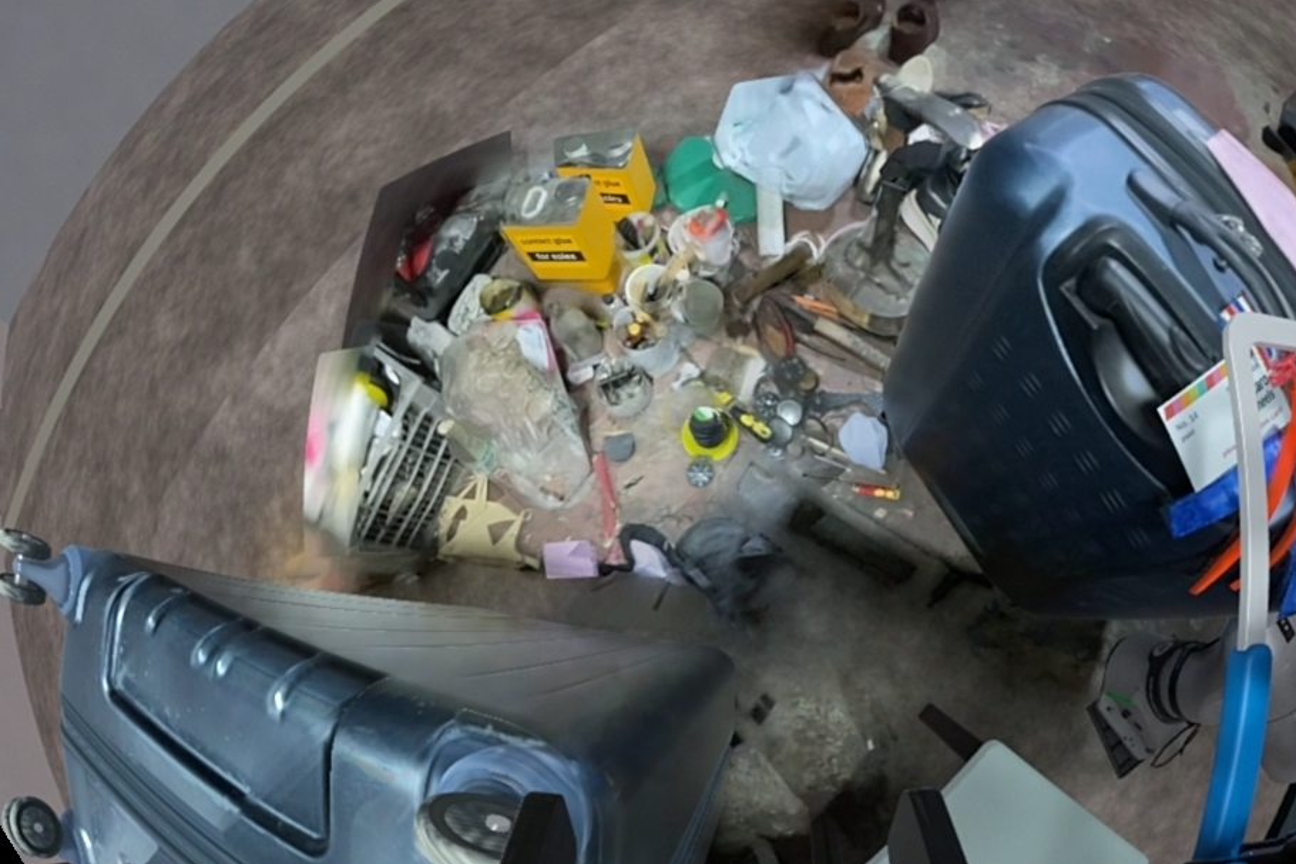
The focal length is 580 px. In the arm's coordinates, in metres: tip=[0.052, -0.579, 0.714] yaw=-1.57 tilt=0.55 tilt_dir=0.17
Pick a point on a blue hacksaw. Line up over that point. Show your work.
Blue hacksaw: at (1232, 826)
Going straight down, the gripper lands at: (782, 620)
Error right in the picture ≈ 0.193 m
Error up in the picture ≈ -0.075 m
Picture right, in the arm's axes = (cos(yaw), sin(yaw)) = (cos(-1.57), sin(-1.57)) = (0.001, -1.000)
Picture up, in the arm's axes = (-sin(yaw), cos(yaw)) = (1.000, 0.001)
Move = error right × picture right + error up × picture up = 0.193 × (0.001, -1.000) + (-0.075) × (1.000, 0.001) = (-0.075, -0.193) m
Target = tip + move = (0.052, -0.579) + (-0.075, -0.193) = (-0.023, -0.772) m
Distance to move = √((-0.075)² + (-0.193)²) = 0.207 m
Lined up before the move (within 0.02 m)? 0.207 ≥ 0.02, so no
